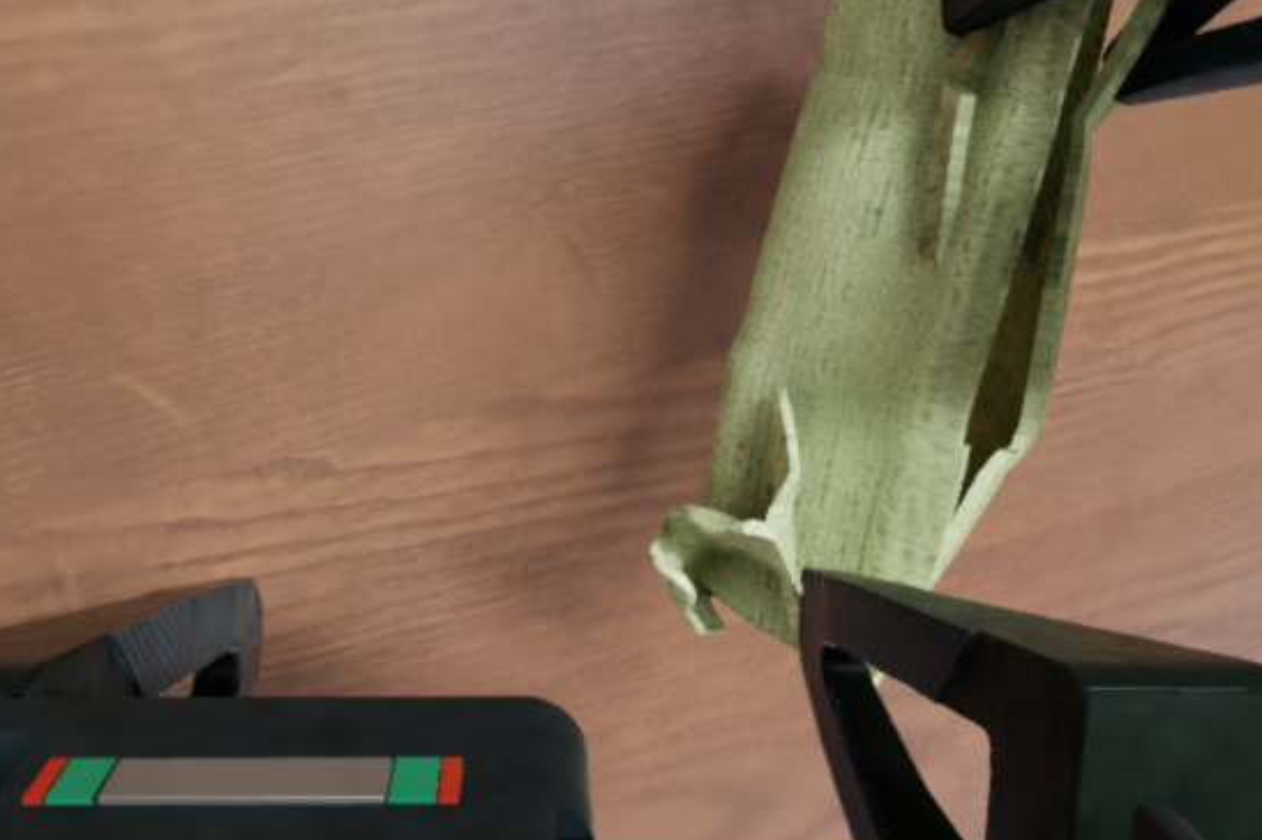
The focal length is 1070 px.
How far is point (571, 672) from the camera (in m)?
0.456
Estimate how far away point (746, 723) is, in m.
0.493
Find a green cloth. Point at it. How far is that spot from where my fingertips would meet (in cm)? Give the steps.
Where the fingertips would meet: pixel (542, 633), depth ≈ 17.4 cm
Green cloth: pixel (907, 165), depth ≈ 22.9 cm
Ahead = object depth − fingertip depth = 22.9 − 17.4 = 5.5 cm
Right of the fingertips ≈ 7.9 cm
Down from the fingertips ≈ -8.2 cm
Distance = √(ahead² + right² + down²) = √(5.5² + 7.9² + (-8.2)²) = 12.6 cm
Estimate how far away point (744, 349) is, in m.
0.264
